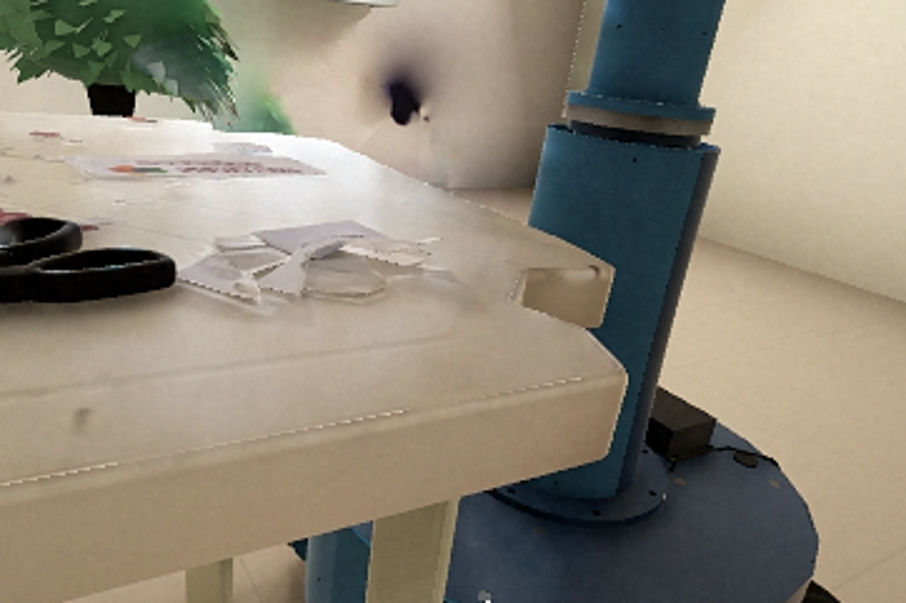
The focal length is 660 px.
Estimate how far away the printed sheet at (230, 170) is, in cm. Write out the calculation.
Actual size ≈ 17.2 cm
Opposite edges: (80, 167), (325, 172)
Apparent size = √((325 − 80)² + (172 − 167)²) = 245 px
Depth = focal length × actual size ÷ apparent size = 660 × 17.2 ÷ 245 = 46.3 cm
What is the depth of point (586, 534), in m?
0.656
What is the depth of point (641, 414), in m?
0.681
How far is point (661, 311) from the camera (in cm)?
63.5
